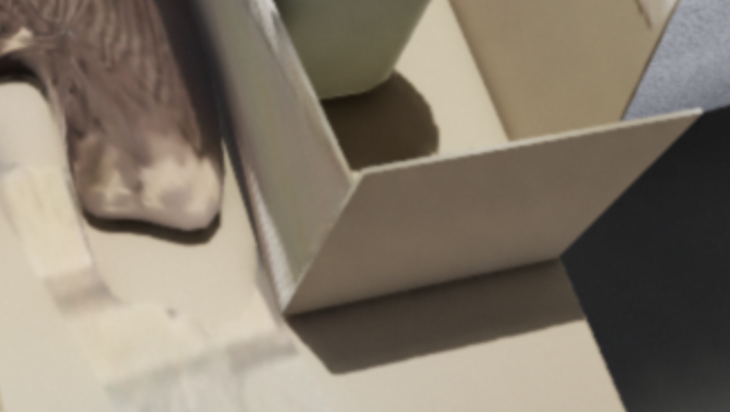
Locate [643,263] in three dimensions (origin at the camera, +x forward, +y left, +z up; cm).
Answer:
(228.4, -47.8, -9.8)

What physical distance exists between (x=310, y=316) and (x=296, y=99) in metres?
0.21

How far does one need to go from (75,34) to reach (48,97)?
5.9 centimetres

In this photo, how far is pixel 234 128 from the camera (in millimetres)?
1039

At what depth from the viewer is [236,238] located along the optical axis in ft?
3.40

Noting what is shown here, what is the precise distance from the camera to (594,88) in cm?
102.9

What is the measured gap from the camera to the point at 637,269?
227.3 centimetres

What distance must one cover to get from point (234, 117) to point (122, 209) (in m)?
0.12

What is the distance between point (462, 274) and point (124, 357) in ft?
0.95

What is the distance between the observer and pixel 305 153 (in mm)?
895

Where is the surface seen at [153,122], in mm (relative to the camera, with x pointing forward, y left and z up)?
(1020, 172, 68)

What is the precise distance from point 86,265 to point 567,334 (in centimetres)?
40.1

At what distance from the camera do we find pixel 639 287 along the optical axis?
225.8 cm

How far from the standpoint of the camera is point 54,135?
1.03 m

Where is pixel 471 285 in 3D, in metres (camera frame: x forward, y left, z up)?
(1.078, -0.087, -0.066)

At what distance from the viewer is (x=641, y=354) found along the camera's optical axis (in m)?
2.20

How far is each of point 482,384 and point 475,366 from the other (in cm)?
1.5

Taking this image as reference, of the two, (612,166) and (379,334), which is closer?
(612,166)

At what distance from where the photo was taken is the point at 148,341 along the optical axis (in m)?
0.98
